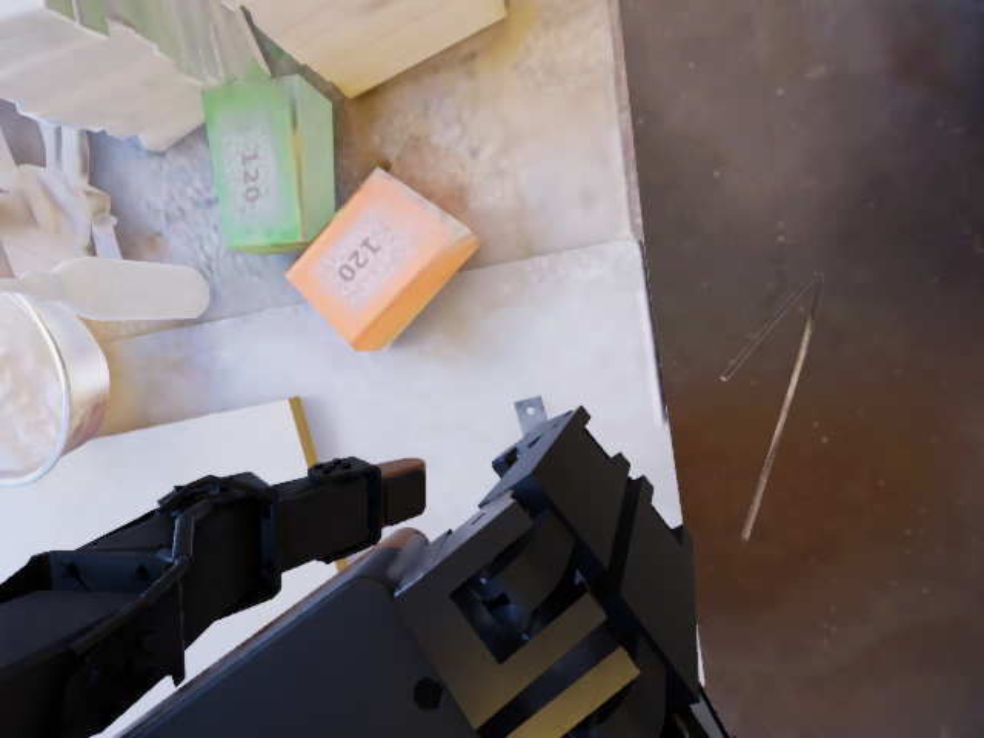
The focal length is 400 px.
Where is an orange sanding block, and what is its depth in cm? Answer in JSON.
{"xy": [359, 268], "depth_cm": 22.5}
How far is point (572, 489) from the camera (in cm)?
9.3
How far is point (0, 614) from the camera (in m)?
0.089
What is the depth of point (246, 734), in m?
0.070
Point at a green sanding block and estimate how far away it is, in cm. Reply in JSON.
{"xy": [283, 202], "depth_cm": 23.6}
